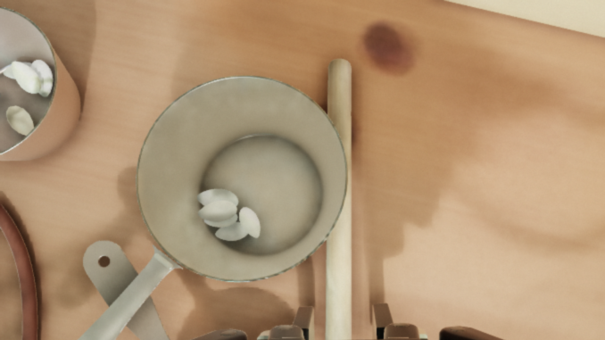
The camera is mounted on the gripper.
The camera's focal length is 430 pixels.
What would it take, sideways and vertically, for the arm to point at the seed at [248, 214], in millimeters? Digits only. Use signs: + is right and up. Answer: (-46, 52)
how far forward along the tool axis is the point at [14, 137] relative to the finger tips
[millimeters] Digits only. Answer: 20
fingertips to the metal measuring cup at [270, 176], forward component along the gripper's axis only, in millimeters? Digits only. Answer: 18
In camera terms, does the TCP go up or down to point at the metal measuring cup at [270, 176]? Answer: up
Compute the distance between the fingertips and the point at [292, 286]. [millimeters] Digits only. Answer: 33
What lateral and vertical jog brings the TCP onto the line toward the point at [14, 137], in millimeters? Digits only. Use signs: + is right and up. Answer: (-164, 91)
